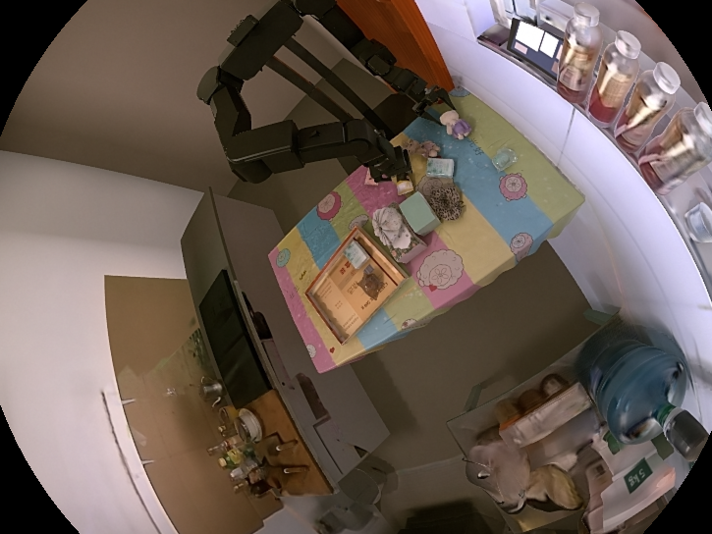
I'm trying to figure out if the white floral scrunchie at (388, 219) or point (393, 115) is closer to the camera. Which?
the white floral scrunchie at (388, 219)

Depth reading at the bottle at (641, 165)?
22 cm

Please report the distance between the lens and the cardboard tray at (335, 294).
89 cm

